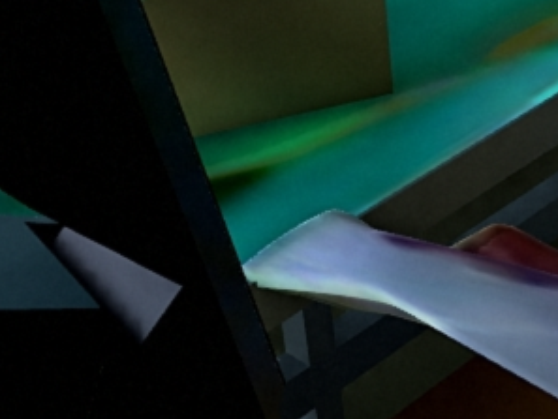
Q1. Please tell me the depth of the spot at (453, 418) as seen from the camera.
a) 109.7 centimetres
b) 192.3 centimetres
A1. a

Q2. Work out which of the spot at (322, 344) and the spot at (369, 134) is closer to the camera.
a) the spot at (369, 134)
b) the spot at (322, 344)
A2. a

Q3. Which is at less depth: the spot at (483, 312) or the spot at (81, 177)?
a) the spot at (483, 312)
b) the spot at (81, 177)
A3. b

